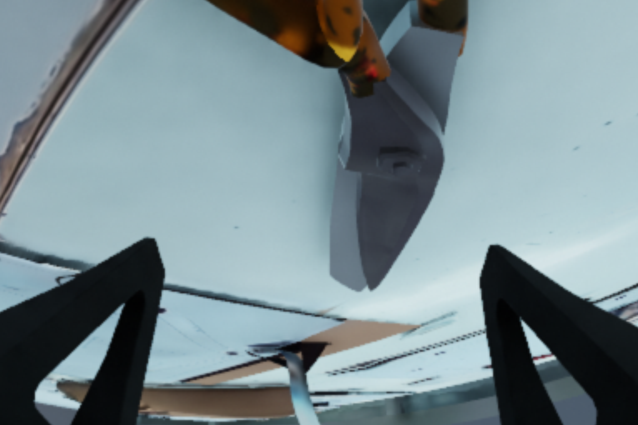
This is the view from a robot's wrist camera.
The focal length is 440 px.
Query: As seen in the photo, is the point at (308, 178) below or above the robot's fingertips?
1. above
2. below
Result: 1. above
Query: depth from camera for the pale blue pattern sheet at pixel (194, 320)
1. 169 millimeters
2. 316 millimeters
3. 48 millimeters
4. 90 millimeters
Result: 2. 316 millimeters
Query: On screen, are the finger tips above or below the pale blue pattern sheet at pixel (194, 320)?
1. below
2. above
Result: 2. above
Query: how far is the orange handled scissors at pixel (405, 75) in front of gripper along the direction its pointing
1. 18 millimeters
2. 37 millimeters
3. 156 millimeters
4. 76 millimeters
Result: 1. 18 millimeters
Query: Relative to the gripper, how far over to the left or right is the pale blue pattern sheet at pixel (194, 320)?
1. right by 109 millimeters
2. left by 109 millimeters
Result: 2. left by 109 millimeters
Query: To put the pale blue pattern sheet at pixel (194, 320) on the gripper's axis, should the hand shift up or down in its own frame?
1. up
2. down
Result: 2. down
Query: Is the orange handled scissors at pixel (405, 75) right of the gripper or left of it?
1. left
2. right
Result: 2. right
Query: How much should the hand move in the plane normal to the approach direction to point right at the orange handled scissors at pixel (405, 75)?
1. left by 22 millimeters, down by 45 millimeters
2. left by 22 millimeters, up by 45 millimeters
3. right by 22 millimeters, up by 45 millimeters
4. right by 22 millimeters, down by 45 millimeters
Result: 3. right by 22 millimeters, up by 45 millimeters
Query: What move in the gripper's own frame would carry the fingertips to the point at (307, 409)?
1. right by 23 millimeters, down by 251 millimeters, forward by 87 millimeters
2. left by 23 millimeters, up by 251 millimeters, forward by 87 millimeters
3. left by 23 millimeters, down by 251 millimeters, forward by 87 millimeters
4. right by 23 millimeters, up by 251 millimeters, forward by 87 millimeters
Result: 3. left by 23 millimeters, down by 251 millimeters, forward by 87 millimeters
